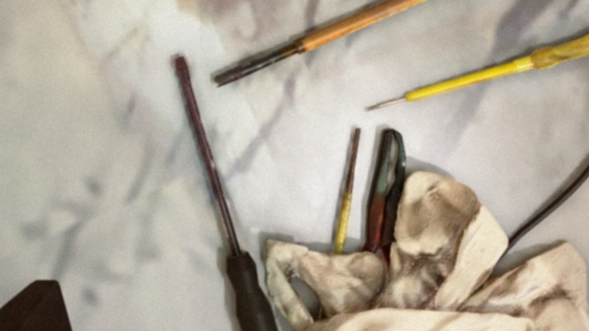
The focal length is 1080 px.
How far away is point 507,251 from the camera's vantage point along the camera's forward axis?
0.82m

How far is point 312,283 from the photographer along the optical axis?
770 millimetres

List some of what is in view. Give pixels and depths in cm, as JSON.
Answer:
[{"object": "yellow screwdriver", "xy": [550, 58], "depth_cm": 77.9}]

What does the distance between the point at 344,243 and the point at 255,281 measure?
71 mm

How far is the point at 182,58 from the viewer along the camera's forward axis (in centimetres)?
72.5

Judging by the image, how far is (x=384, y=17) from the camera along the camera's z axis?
74.9 centimetres

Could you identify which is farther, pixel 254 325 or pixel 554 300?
pixel 554 300

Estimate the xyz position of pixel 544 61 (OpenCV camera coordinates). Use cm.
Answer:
(18.3, -7.6, 77.9)

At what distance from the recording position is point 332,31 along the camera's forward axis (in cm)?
74.0

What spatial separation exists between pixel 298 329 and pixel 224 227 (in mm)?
98

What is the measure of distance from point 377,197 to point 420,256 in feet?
0.17

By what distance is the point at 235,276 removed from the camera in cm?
75.3

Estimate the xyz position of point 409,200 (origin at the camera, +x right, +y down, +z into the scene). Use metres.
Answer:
(0.082, 0.025, 0.766)

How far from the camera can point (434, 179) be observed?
768 mm

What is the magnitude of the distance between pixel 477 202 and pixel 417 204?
4.9 cm

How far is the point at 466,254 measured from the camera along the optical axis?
2.509 feet
